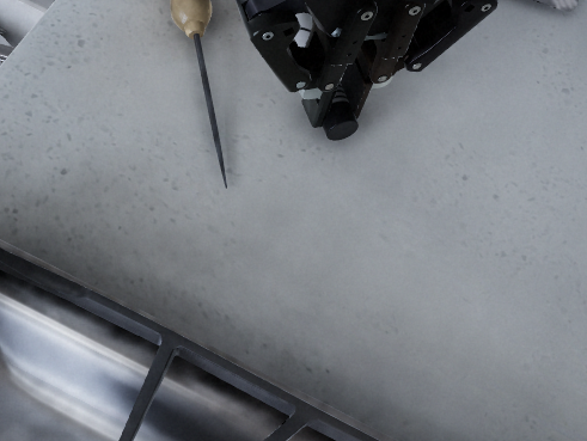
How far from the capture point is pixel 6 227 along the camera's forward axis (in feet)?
1.333

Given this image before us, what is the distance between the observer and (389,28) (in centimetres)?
39.1

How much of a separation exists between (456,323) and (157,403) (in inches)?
6.41

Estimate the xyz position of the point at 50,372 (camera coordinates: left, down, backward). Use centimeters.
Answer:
(12.0, 7.5, -39.0)

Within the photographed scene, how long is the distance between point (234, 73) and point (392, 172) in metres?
0.112

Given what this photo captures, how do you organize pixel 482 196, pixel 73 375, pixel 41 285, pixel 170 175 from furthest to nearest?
pixel 482 196, pixel 170 175, pixel 73 375, pixel 41 285

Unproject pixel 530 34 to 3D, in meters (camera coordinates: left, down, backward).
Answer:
(-0.158, -0.125, -0.529)

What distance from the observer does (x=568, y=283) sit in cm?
44.9

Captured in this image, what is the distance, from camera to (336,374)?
40.2 centimetres

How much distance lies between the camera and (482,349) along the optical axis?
42.2cm

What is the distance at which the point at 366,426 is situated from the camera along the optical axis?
381 millimetres

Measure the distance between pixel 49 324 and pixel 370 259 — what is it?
171 millimetres

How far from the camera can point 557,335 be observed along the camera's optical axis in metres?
0.434

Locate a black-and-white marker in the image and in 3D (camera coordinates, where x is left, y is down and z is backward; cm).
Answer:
(344, 126), at (-2.9, -5.3, -44.5)

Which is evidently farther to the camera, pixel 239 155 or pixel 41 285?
pixel 239 155

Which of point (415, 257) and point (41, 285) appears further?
point (415, 257)

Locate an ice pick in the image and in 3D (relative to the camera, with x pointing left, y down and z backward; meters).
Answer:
(188, 4), at (0.062, -0.128, -0.462)

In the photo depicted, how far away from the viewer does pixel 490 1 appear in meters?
0.393

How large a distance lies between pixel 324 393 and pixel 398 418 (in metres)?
0.039
